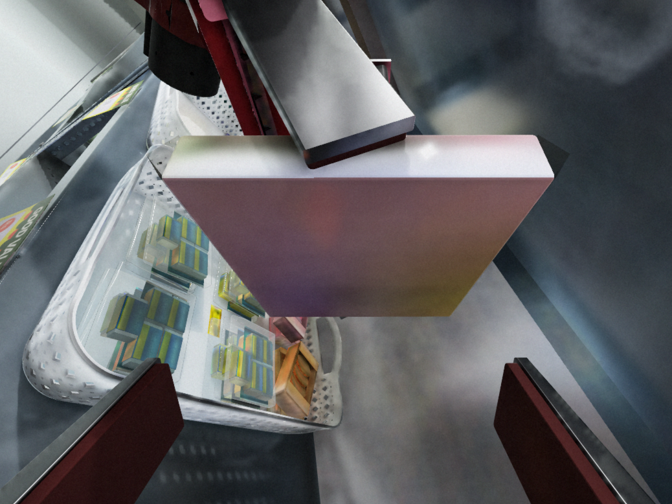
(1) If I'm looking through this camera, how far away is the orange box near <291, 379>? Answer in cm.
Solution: approximately 38.5 cm
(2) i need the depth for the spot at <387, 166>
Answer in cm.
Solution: approximately 6.2 cm
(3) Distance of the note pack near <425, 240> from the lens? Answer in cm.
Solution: approximately 7.9 cm
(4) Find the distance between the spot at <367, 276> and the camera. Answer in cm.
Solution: approximately 9.9 cm
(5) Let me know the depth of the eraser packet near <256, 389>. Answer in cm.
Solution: approximately 33.2 cm
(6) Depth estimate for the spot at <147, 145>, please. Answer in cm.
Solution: approximately 42.4 cm
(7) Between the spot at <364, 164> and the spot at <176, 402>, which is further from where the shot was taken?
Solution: the spot at <176, 402>
